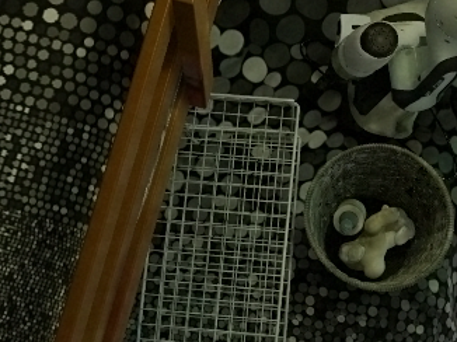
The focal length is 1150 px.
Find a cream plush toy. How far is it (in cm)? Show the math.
Location: (379, 231)
Edges: (352, 268), (406, 215)
Apparent size = √((406 - 352)² + (268 - 215)²) = 76 px
Real size ≈ 15.6 cm
Distance = focal length × real size / apparent size = 1150 × 15.6 / 76 = 236.1 cm
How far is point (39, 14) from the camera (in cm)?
157.1
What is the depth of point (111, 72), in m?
1.573
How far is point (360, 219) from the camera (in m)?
2.309
